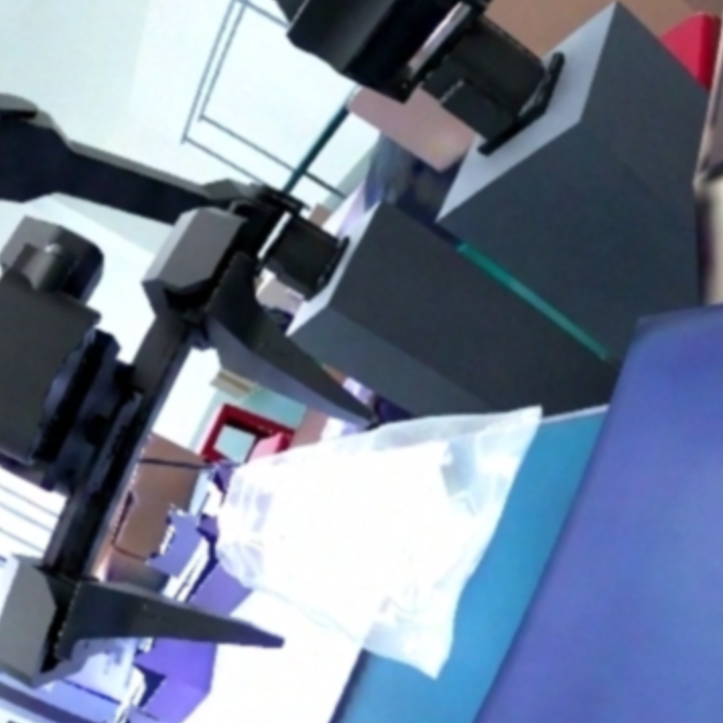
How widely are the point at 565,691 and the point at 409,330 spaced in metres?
0.532

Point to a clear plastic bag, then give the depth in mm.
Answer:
(390,569), 137 mm

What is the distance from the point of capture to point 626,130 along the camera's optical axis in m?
0.294

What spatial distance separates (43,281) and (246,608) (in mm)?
225

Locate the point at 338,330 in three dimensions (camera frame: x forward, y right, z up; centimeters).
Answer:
(62.0, -2.4, 3.2)

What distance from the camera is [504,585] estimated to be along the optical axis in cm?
15.0

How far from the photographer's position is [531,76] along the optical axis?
0.334 metres

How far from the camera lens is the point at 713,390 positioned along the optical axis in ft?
0.310

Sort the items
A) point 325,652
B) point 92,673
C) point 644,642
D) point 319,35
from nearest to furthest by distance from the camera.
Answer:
1. point 644,642
2. point 325,652
3. point 319,35
4. point 92,673

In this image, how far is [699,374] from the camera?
100 mm

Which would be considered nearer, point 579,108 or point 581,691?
point 581,691

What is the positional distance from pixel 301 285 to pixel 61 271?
48.5cm

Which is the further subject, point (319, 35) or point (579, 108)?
point (319, 35)

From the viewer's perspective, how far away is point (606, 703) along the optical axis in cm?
7.9

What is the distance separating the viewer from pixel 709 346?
0.101 meters

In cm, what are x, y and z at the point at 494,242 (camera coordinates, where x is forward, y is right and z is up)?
(39.5, 8.7, 8.0)

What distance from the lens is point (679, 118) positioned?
1.062ft

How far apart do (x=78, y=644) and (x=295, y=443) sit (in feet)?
3.127
